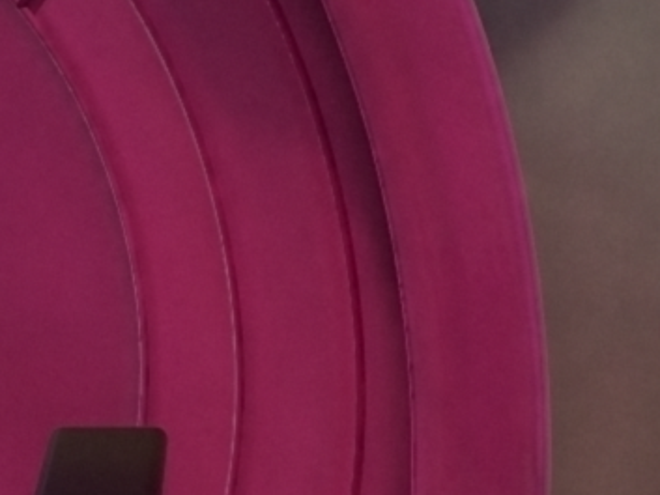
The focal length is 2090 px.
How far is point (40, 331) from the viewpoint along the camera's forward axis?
193 mm

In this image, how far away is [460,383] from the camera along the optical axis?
0.153 metres

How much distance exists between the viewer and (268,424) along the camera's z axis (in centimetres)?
18.0

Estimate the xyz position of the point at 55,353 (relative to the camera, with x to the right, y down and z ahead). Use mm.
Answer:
(-25, 10, 193)

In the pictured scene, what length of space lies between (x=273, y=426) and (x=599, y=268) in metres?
0.046

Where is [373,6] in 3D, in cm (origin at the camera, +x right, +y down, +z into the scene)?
(0.3, -1.7, 15.2)

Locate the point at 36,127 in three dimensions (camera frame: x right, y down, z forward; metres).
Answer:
(-0.027, -0.011, 0.190)

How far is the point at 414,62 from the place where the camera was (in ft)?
0.495

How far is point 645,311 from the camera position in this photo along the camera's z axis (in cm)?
20.6

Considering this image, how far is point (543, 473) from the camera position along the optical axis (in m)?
0.152

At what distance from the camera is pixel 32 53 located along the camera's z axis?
0.618 ft

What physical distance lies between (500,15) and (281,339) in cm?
6.2

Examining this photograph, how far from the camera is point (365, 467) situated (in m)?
0.175

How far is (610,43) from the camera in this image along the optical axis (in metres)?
0.218
